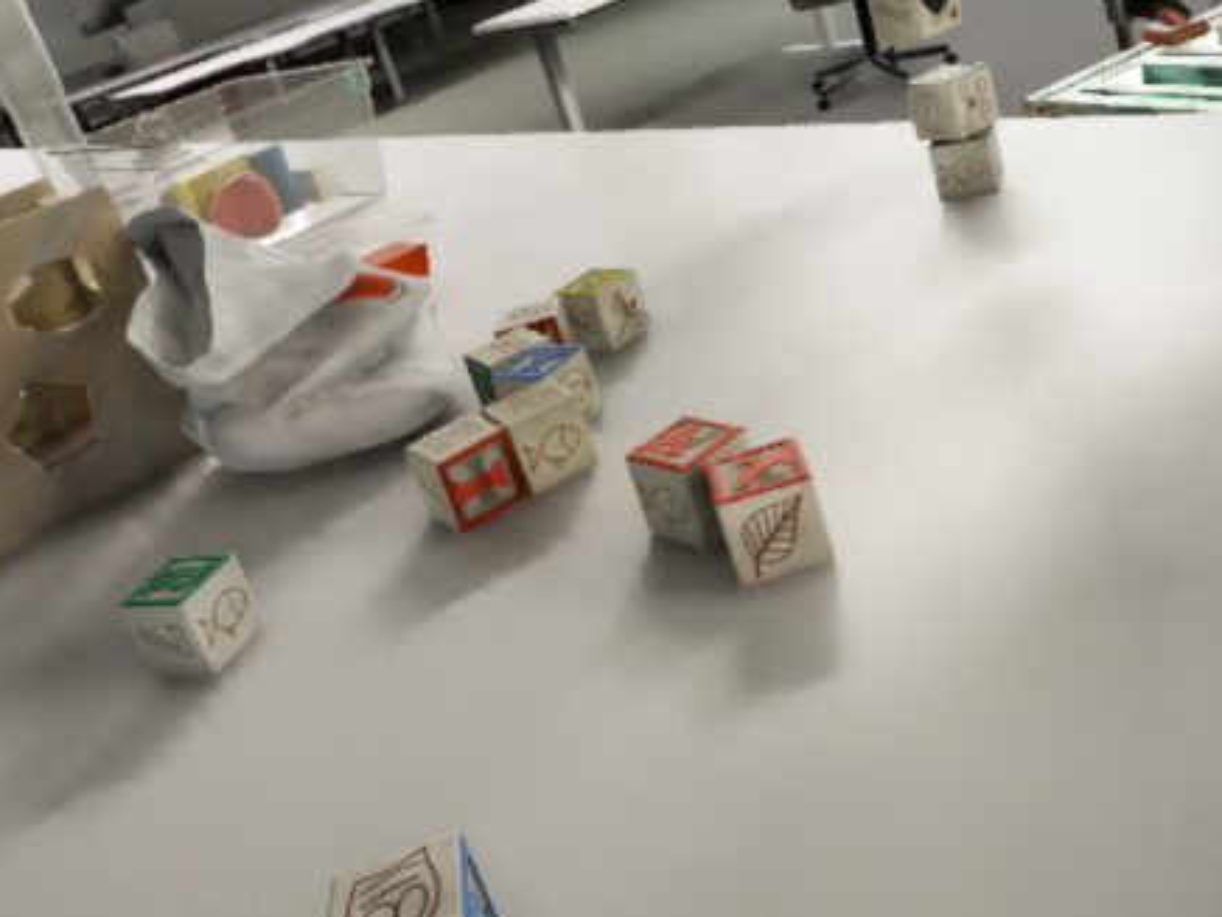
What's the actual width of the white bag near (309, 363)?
0.140 m.
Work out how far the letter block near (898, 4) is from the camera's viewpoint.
0.606 m.
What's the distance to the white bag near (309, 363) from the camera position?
0.574 m.
